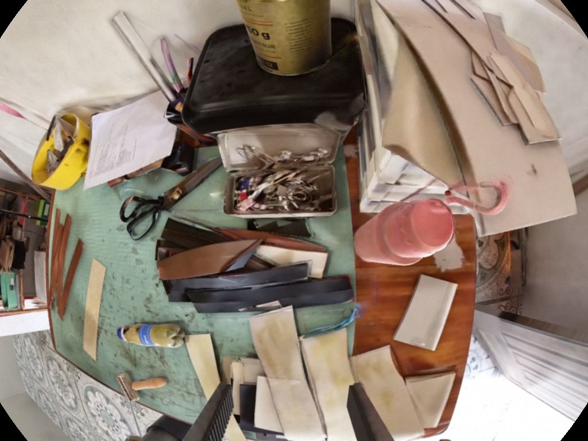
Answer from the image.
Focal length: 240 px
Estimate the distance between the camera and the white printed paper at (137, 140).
0.432 metres.
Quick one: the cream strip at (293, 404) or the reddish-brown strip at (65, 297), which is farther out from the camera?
The reddish-brown strip.
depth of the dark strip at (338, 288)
0.374 metres.
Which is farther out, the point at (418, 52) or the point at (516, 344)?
The point at (516, 344).
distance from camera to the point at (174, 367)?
0.396 metres.
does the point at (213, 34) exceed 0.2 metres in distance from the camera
Yes.
